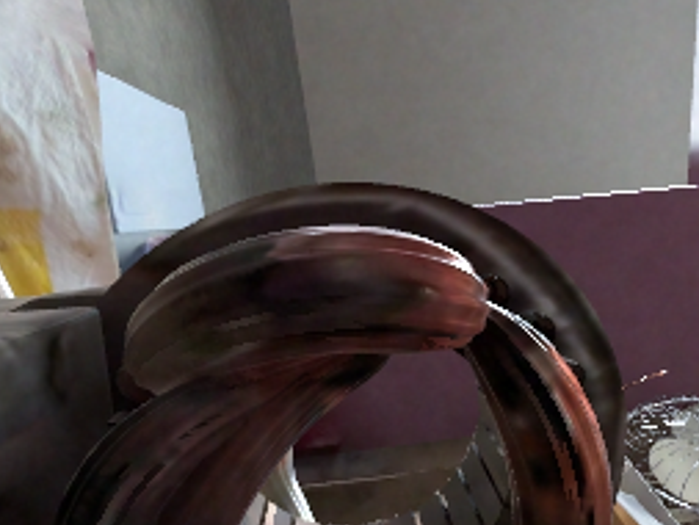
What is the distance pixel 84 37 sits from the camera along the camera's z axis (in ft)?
1.303

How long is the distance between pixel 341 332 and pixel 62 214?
328 mm

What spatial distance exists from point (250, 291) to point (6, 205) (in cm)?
29.2

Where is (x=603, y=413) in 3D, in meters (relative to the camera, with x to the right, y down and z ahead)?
(0.072, 0.043, 0.130)

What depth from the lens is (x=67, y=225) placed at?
1.232 ft

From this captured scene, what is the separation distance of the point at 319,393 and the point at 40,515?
5.5cm

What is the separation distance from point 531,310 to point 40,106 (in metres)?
0.344

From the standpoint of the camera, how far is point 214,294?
3.89 inches

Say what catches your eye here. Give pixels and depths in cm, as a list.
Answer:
- motor stator [330,291]: 9.4 cm

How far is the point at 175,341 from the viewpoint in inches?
3.97

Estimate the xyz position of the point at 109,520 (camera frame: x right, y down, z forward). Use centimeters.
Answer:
(-3.8, 4.4, 9.1)

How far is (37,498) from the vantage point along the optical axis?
0.106 m

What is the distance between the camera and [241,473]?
3.82 inches

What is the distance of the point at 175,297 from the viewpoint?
0.102 metres

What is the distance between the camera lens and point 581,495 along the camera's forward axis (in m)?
0.104
